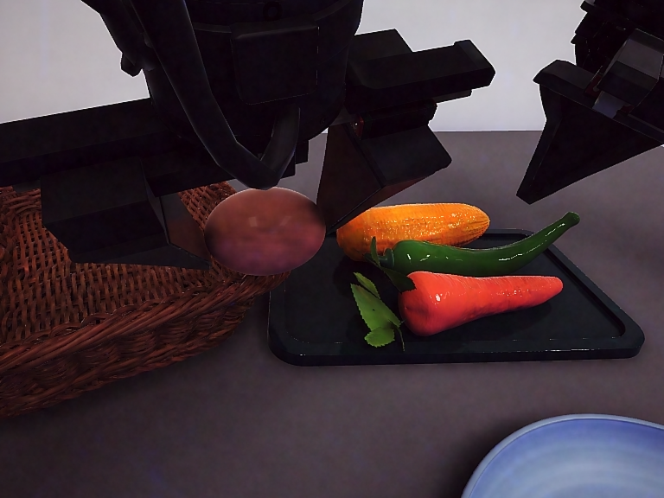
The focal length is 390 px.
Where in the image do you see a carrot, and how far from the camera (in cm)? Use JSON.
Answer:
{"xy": [435, 296], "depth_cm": 24.4}

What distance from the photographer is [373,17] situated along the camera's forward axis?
0.597 meters

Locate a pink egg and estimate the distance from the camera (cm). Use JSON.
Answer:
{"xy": [282, 231], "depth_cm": 17.6}

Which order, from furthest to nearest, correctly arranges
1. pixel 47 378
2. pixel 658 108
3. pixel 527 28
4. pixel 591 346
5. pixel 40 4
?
pixel 527 28, pixel 40 4, pixel 591 346, pixel 47 378, pixel 658 108

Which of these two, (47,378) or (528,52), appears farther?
(528,52)

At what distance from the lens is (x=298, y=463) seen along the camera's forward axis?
195 mm

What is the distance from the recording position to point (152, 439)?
7.90 inches

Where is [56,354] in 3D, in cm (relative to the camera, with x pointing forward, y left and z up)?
(16.6, 11.6, -4.5)

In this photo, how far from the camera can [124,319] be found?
0.588ft

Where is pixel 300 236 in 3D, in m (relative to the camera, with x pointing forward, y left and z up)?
(0.181, 0.015, 0.006)

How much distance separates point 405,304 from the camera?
10.03 inches

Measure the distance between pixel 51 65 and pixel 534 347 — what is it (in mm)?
653

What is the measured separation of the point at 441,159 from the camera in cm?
14.5

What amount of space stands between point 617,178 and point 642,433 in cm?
50.2

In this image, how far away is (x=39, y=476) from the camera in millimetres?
182

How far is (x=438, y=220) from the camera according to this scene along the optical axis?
326 millimetres

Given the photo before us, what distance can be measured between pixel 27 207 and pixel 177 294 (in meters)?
0.267

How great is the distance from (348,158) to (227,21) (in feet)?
0.290

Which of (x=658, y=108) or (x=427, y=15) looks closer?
(x=658, y=108)
